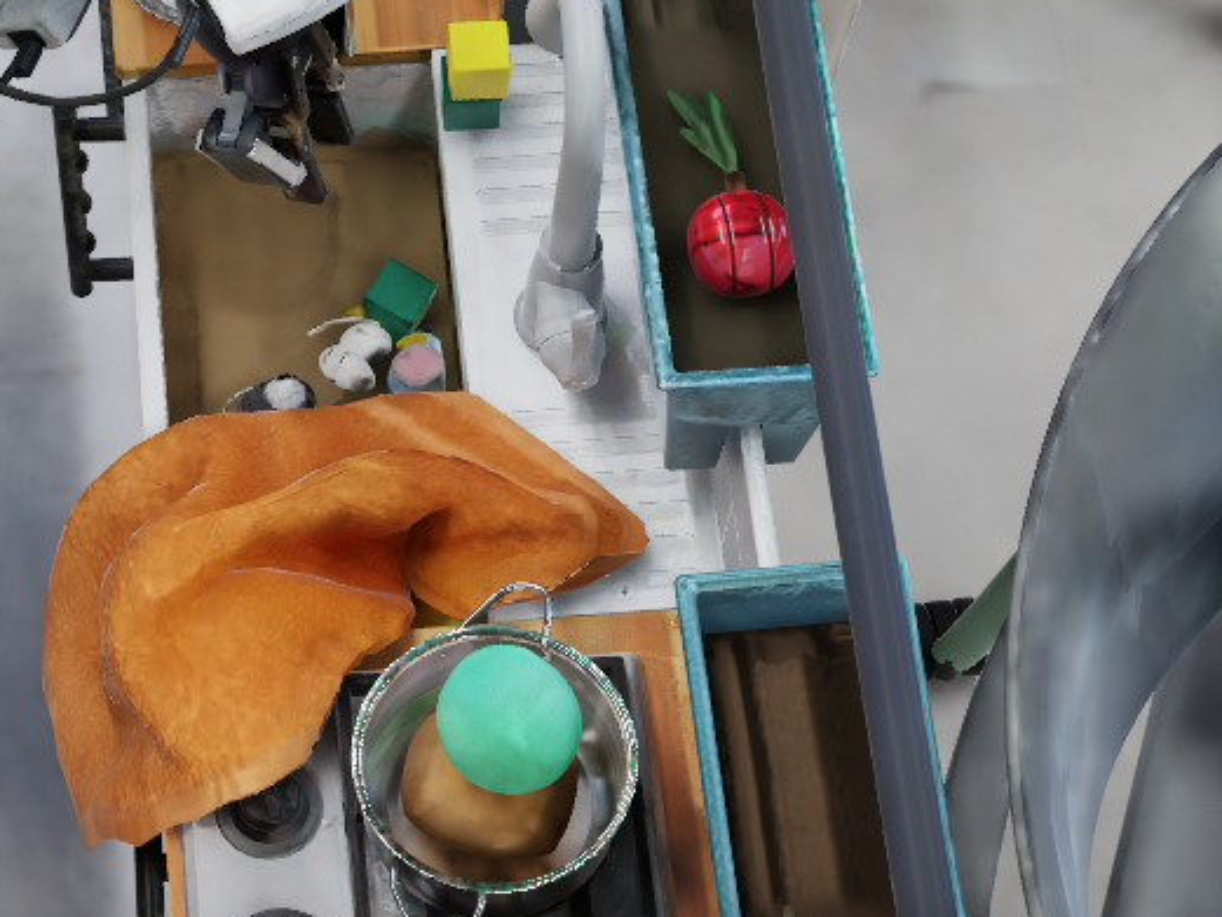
**Question:** teleop here, will the green ball near (510, 714) fit between the pads at 0.041 meters open?
**Answer:** no

